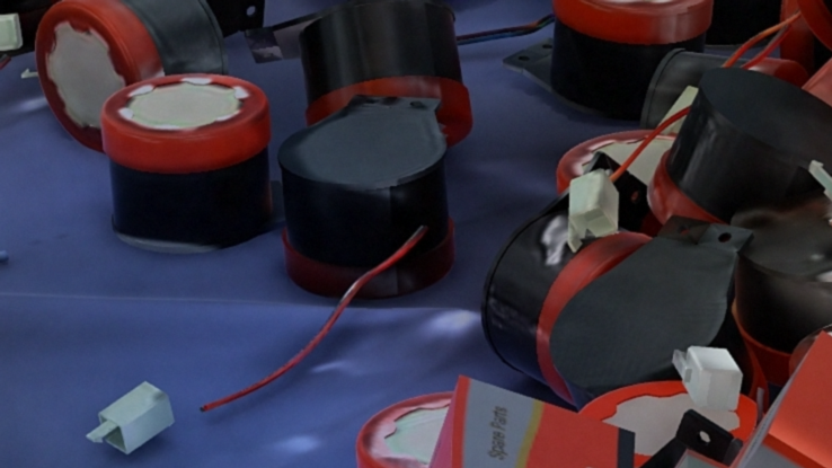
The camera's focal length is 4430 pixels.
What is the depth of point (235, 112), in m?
1.357
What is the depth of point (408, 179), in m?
1.311
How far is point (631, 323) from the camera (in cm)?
120.1
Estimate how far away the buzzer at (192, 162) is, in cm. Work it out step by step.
Actual size ≈ 4.9 cm
Edges: (109, 172), (268, 154)
Size in pixels = √((268 - 109)² + (172 - 154)²) = 160 px
Depth = focal length × actual size / size in pixels = 4430 × 4.9 / 160 = 135.7 cm
